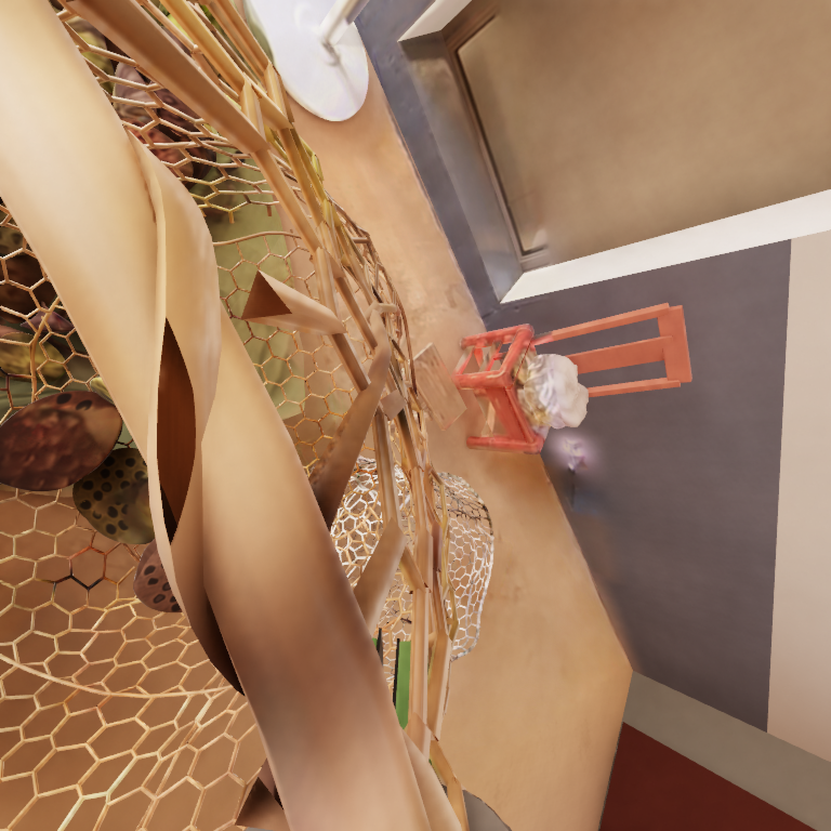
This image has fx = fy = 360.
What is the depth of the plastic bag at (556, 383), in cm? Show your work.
Actual size ≈ 26.2 cm
Edge pixels: (556, 354), (556, 428)
Size in pixels = 428 - 354 = 74 px
Depth = focal length * actual size / size in pixels = 360 * 26.2 / 74 = 127.5 cm
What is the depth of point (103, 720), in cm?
32.4
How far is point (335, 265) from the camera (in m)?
0.06
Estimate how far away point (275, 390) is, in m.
0.83
